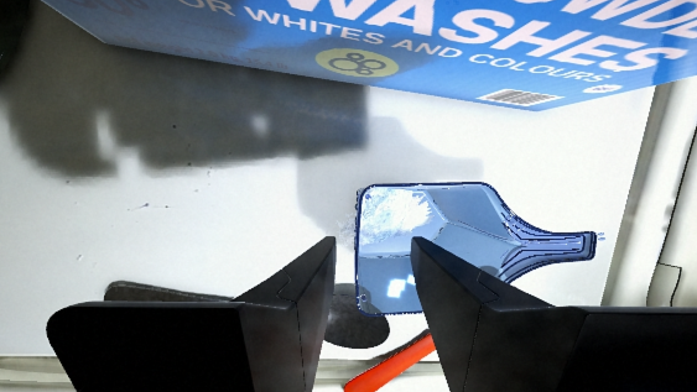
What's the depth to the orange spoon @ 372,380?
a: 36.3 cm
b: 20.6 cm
b: 20.6 cm
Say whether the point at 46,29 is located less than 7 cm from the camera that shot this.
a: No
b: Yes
a: No
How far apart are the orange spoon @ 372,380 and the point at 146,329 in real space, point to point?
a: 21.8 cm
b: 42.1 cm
a: 21.8 cm
